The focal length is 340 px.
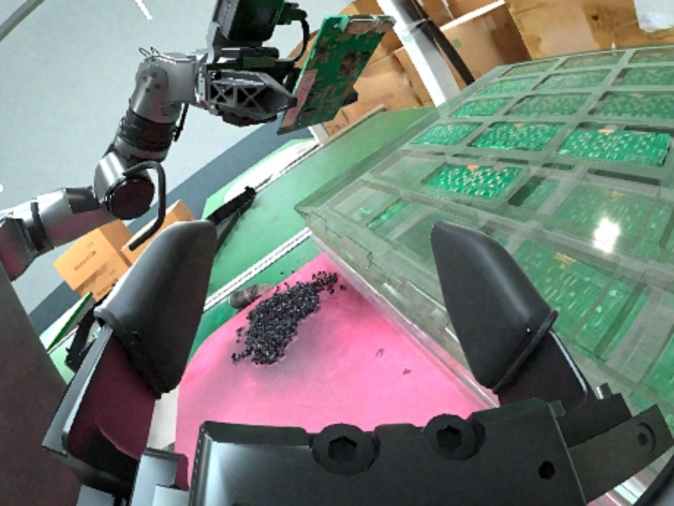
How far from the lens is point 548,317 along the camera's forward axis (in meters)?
0.061

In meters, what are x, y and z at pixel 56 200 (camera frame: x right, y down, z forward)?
(-0.311, -0.050, 0.284)

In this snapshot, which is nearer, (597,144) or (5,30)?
(597,144)

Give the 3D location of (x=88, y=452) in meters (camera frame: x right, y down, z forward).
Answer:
(-0.036, 0.032, 0.035)

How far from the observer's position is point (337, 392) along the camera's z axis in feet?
0.818

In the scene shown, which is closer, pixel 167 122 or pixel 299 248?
pixel 167 122

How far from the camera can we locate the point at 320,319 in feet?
1.119

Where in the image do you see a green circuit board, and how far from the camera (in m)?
(336, 75), 0.177 m

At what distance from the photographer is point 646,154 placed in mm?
156

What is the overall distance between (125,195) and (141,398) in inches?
13.27

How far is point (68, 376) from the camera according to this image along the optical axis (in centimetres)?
66.4

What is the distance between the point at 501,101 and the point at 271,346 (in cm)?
39.6

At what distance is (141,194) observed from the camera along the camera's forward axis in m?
0.336

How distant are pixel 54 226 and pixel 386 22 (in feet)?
1.235

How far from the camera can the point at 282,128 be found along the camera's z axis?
202 mm

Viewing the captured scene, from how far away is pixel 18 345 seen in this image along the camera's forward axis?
202mm

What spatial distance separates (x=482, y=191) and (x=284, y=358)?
23.1 centimetres

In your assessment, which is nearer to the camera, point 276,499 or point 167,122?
point 276,499
